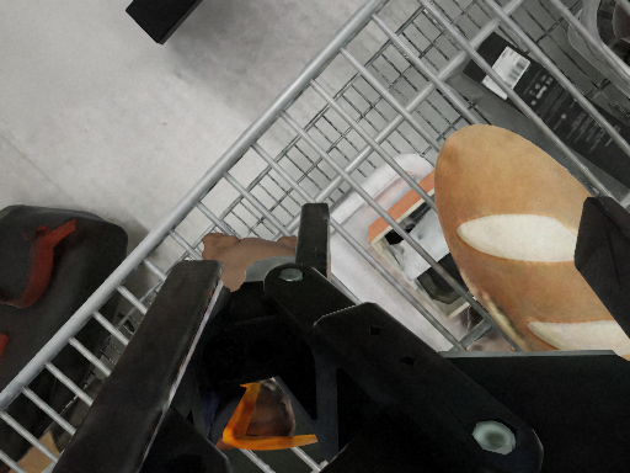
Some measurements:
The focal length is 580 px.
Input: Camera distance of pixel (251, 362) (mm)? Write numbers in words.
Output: One hundred twenty millimetres.
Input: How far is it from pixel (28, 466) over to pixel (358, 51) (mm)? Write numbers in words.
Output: Seven hundred ninety-eight millimetres.
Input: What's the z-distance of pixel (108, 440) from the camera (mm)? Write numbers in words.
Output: Seventy-six millimetres.
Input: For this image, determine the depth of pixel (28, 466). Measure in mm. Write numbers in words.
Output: Seven hundred ninety-nine millimetres.
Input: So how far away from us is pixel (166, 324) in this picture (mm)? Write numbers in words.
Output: Ninety-nine millimetres.
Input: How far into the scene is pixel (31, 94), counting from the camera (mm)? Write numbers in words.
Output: One thousand millimetres.
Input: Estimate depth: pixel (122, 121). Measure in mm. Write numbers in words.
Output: One thousand one millimetres.
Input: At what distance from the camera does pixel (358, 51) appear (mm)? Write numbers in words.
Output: Nine hundred fifty-eight millimetres.
